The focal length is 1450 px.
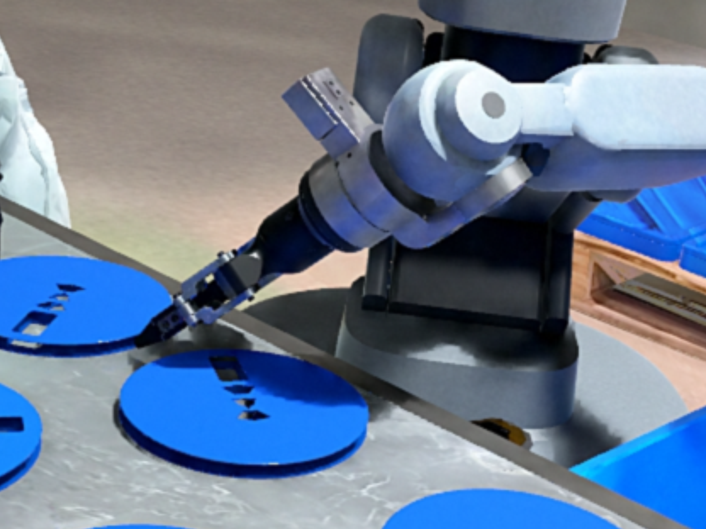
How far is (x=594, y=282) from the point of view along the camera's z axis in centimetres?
247.5

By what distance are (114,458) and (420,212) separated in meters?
0.268

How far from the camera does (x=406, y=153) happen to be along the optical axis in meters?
0.982

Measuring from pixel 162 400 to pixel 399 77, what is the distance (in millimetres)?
384

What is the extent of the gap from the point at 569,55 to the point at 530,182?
22.4 centimetres

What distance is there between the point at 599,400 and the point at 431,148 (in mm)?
627

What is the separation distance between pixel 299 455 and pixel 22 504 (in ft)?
0.606

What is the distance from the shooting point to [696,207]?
2561mm

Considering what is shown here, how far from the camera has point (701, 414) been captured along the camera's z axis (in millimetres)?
1262

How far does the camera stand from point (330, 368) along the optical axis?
114.2cm

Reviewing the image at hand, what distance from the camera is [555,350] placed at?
144.0cm

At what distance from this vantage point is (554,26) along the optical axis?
1.198m

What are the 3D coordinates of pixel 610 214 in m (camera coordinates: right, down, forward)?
(0.438, -0.085, 2.465)

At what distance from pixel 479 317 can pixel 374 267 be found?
0.118 meters

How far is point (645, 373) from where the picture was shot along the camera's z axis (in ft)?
5.283

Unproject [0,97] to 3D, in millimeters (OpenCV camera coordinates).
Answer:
(-374, -178, 1565)

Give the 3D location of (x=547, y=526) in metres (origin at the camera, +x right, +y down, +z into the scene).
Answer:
(0.125, 0.169, 0.934)

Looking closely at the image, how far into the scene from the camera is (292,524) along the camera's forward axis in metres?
0.925
